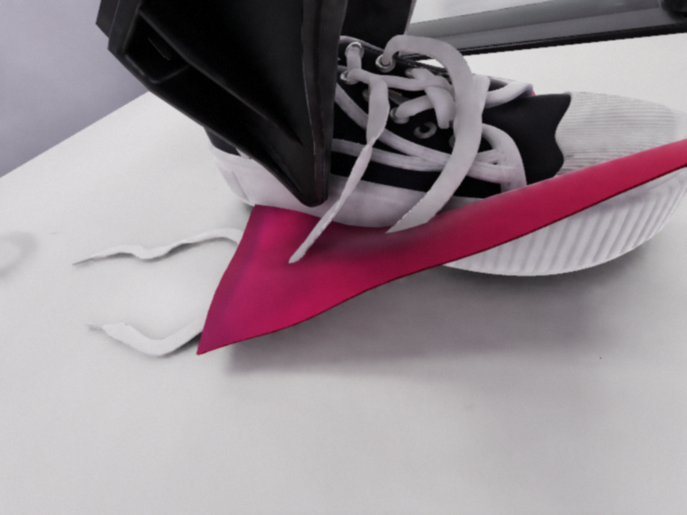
**Question:** Distance of the lace seen at (376, 125) relative to the pinkish-red rectangular sheet seen at (248, 296), in centimeters?
**Answer:** 9.0 cm

**Question:** Looking at this photo, what's the depth of the pinkish-red rectangular sheet seen at (248, 296), in centimeters?
**Answer:** 11.6 cm

**Question:** In three-dimensional space, how far apart are the point at (286, 502) and the point at (95, 484), in centimeters?
**Answer:** 8.4 cm

**Question:** From where this photo was taken, how far away is the lace seen at (376, 125), in centimeters?
**Answer:** 9.9 cm

**Question:** Give the 3D distance separating the point at (378, 54) and the point at (55, 12). Give it in centimeters.
**Answer:** 65.1 cm

**Question:** distance the point at (614, 125) and the point at (191, 493)
Give it in centimeters.
**Answer:** 21.3 cm

**Question:** Between the point at (122, 247) and the point at (95, 484), which is further from where the shot was taken?
**Answer:** The point at (122, 247)

**Question:** How far does the point at (286, 502) lie from the point of view of this shot, in centimeters?
**Answer:** 8.9 cm

